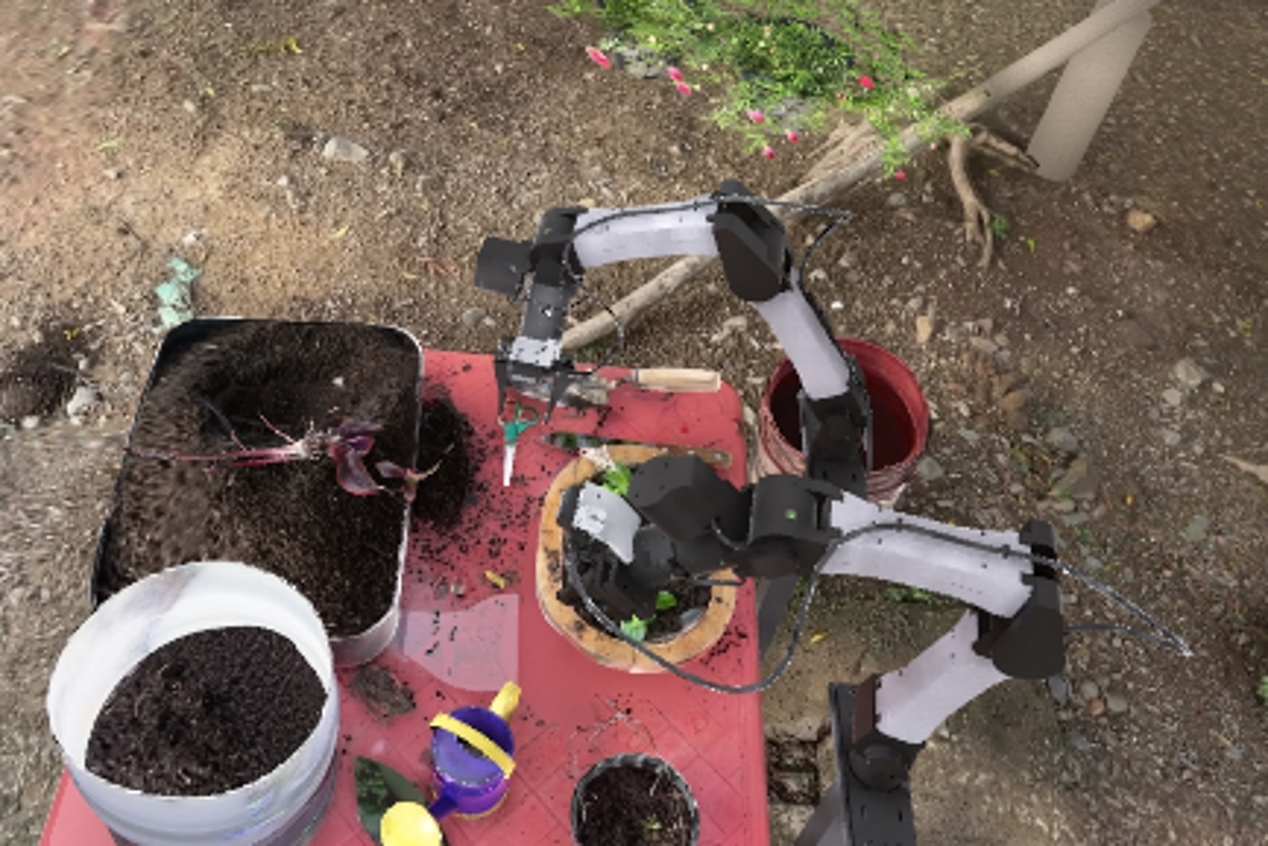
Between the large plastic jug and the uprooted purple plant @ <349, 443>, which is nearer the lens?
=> The large plastic jug is in front.
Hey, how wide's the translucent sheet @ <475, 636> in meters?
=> 0.09 m
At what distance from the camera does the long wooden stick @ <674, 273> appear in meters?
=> Roughly 2.73 m from the viewpoint.
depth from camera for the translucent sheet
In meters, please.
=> Looks like 1.48 m.
